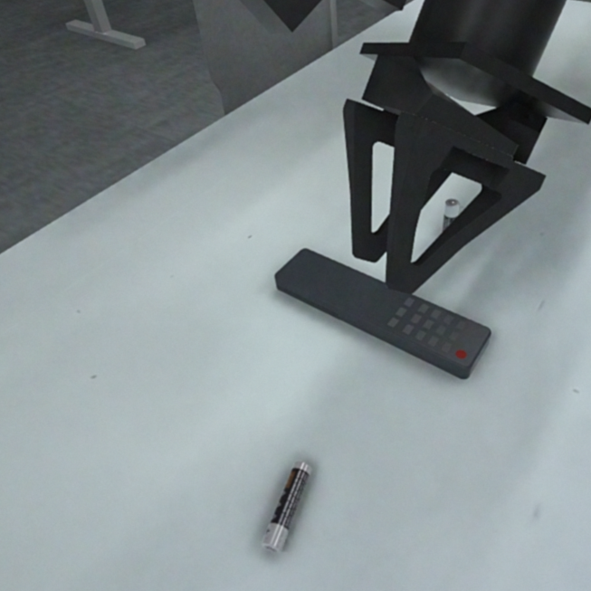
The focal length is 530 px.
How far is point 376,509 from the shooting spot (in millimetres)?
271

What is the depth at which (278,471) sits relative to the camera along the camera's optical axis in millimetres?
293

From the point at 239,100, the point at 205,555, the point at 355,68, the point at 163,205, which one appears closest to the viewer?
the point at 205,555

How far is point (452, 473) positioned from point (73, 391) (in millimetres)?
232

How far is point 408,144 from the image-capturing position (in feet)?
0.648

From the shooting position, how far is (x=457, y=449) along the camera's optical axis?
0.943 feet

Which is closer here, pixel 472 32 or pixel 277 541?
pixel 472 32

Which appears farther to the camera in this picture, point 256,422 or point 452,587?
point 256,422

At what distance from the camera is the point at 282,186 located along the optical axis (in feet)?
1.570

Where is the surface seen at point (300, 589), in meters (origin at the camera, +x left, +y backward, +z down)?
(-0.004, -0.252, 0.136)

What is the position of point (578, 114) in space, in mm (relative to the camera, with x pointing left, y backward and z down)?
(-110, -191, -70)

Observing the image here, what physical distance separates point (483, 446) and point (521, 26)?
8.33 inches

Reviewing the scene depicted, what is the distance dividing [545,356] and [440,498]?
0.387 feet

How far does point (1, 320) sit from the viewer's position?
0.397 meters

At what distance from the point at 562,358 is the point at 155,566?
0.256m

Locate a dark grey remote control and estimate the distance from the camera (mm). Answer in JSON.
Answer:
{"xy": [441, 348], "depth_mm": 318}

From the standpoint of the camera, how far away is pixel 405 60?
0.700 feet

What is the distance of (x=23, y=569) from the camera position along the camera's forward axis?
0.277 metres

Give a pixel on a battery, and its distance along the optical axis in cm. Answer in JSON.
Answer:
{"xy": [296, 473], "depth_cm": 28.0}
